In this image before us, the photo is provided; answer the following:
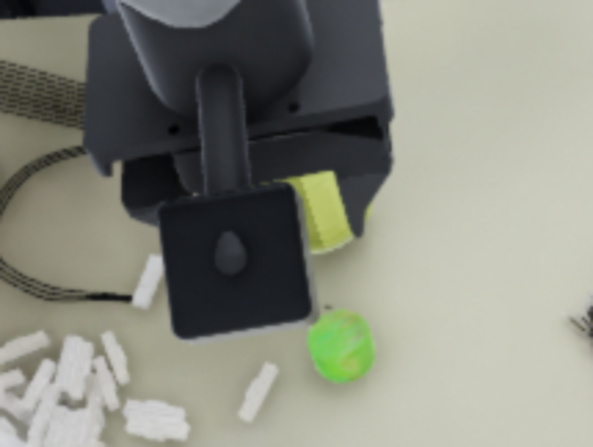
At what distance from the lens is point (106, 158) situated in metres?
0.441

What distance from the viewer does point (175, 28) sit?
1.330 feet

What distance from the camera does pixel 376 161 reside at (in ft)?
1.465

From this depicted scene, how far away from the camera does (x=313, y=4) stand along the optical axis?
0.459 m

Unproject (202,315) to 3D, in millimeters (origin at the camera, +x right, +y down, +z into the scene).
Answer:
(-27, 27, 386)

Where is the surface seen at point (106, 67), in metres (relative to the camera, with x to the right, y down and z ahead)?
(-0.065, -0.053, 0.462)

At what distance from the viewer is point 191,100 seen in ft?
1.414

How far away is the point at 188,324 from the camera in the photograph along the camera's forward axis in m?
0.386

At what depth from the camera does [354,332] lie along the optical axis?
2.028ft

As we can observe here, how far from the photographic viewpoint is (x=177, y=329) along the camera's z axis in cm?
38.7

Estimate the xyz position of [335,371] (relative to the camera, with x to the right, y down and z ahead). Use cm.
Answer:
(1.8, 6.8, 61.7)

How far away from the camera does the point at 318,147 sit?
44.4cm
